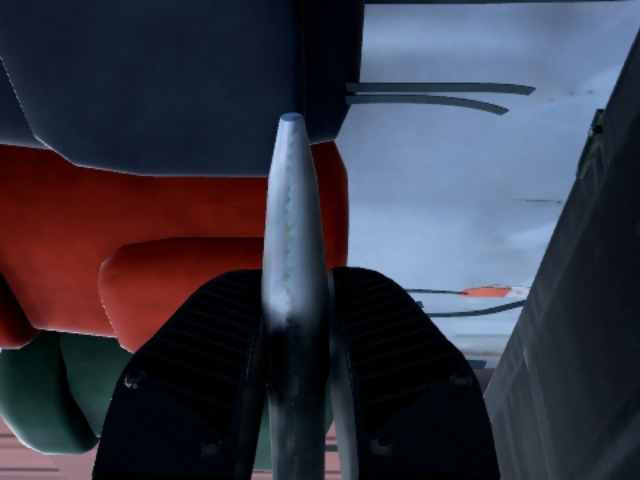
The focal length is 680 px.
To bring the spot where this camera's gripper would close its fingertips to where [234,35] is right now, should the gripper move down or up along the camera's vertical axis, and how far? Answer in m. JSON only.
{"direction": "up", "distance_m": 0.163}

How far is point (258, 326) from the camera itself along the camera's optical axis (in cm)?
13.6

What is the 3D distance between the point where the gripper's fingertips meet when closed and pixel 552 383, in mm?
380

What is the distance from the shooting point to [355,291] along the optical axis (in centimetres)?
14.7

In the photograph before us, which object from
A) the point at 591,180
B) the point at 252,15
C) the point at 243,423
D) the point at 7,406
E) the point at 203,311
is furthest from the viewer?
the point at 7,406

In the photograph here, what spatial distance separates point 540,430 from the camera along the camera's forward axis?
1.693ft

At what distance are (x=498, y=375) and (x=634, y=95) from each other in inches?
13.17

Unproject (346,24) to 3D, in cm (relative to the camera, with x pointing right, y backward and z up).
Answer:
(2.1, -55.6, 17.5)

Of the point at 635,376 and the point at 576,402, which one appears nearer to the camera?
the point at 635,376

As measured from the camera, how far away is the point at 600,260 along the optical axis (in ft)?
1.347

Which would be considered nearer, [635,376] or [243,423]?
[243,423]

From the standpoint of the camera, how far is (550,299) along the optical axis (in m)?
0.498

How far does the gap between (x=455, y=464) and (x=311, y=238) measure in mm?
47

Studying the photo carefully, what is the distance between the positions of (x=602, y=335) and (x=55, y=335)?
0.863m

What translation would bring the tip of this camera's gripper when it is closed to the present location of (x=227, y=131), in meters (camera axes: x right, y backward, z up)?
(-0.072, -0.402, 0.105)

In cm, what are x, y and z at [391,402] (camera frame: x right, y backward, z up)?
(1.2, -12.0, -2.8)

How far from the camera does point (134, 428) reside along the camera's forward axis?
113 millimetres

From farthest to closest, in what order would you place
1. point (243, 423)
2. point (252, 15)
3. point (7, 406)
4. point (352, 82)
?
point (7, 406), point (352, 82), point (252, 15), point (243, 423)

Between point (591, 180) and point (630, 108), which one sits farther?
point (591, 180)

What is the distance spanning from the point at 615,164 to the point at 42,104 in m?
0.430

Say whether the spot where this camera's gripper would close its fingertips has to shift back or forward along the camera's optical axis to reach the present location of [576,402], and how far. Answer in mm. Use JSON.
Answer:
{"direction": "forward", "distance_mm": 283}

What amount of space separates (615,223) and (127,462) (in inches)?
13.73

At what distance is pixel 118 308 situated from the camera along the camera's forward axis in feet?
2.562

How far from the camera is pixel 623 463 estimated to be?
379 mm

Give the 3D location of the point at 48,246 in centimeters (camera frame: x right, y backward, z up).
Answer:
(-30.5, -76.4, -0.7)

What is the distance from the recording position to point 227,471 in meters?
0.107

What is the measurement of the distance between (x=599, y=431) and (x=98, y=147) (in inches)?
17.32
